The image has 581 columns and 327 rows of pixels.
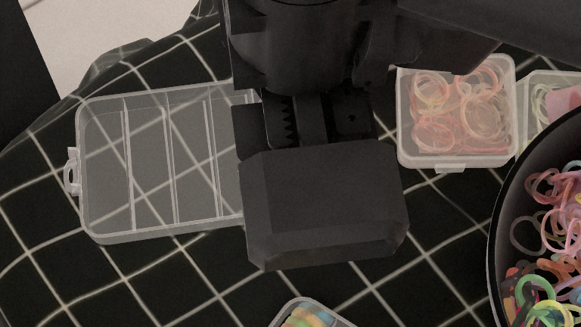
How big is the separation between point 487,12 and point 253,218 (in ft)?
0.395

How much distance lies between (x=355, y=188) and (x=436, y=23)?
69mm

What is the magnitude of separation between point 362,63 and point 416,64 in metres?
0.028

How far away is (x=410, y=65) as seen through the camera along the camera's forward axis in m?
0.366

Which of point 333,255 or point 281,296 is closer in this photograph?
point 333,255

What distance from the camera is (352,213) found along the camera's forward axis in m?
0.338

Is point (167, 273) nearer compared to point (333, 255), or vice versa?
point (333, 255)

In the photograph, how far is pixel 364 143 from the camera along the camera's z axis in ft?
1.149

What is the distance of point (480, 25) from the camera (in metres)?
0.280

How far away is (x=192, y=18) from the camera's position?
0.787 m

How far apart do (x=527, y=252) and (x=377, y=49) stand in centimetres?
16.2

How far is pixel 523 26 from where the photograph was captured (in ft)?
0.891

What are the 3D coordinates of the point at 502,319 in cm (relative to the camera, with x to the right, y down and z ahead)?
(9.3, 6.9, 40.3)

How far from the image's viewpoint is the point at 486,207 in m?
0.496

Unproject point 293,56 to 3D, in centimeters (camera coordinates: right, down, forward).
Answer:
(0.1, -4.0, 33.9)

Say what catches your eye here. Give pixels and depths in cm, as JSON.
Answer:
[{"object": "clear compartment box", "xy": [344, 322], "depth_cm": 45.7}, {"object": "green rubber band", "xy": [520, 298], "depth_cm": 42.9}]

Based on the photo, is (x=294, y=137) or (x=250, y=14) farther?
(x=294, y=137)

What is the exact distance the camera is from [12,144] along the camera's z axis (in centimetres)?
50.2
